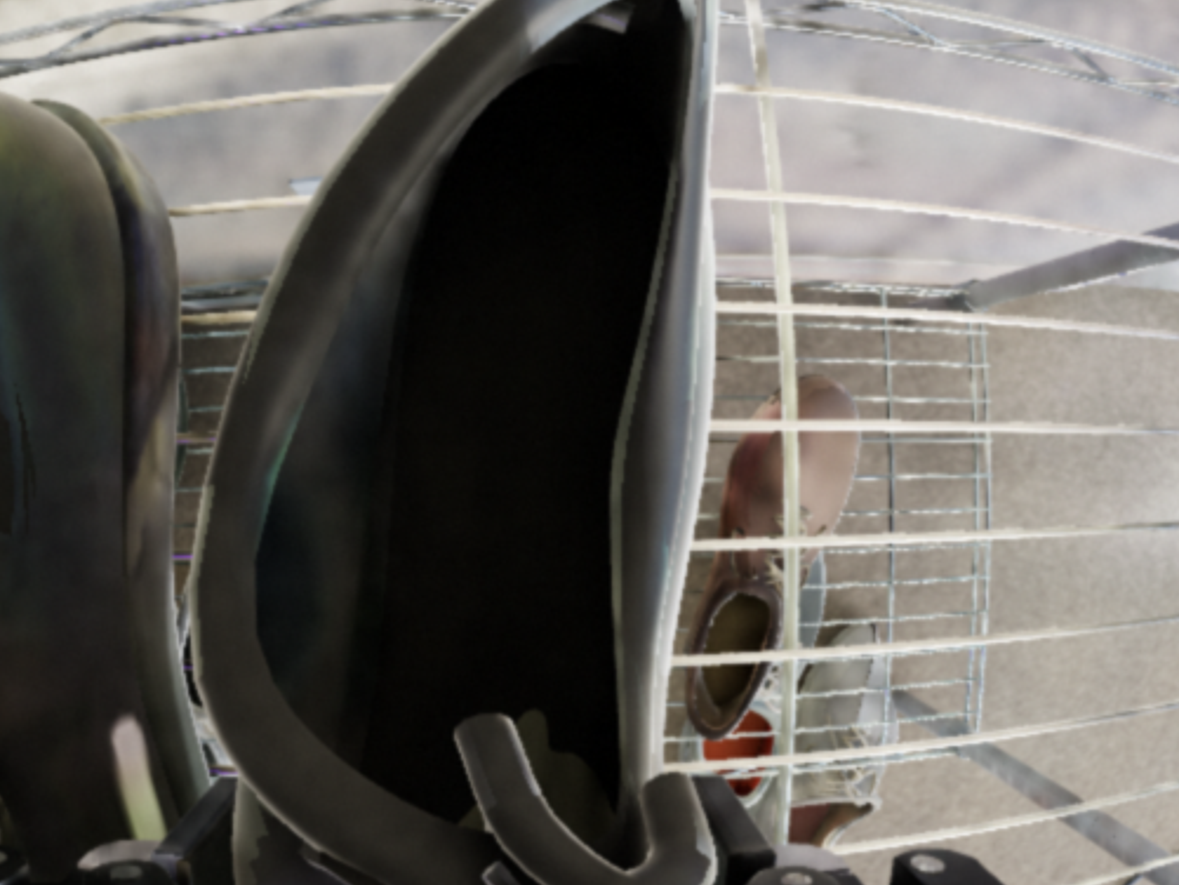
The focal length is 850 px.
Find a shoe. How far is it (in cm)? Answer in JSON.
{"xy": [474, 467], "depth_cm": 15.5}
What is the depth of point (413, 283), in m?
0.152
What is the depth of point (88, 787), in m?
0.159
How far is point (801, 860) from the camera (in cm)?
11.2
